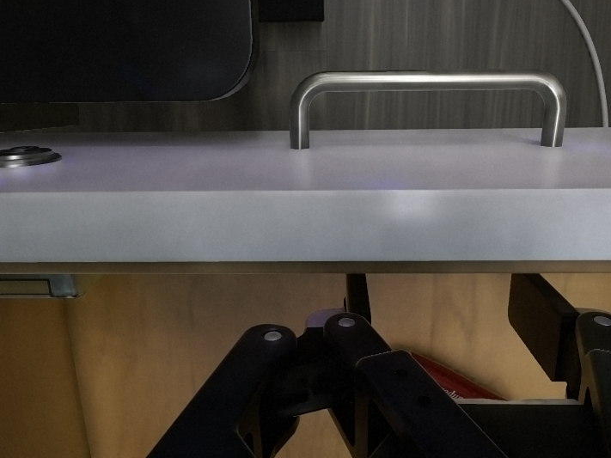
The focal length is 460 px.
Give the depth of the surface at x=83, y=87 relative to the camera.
Maybe 0.171 m.
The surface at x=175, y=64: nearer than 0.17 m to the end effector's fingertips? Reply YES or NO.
YES.
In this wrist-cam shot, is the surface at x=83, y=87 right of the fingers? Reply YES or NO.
NO.
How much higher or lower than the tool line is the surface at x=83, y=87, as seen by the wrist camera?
Move 0.071 m up.
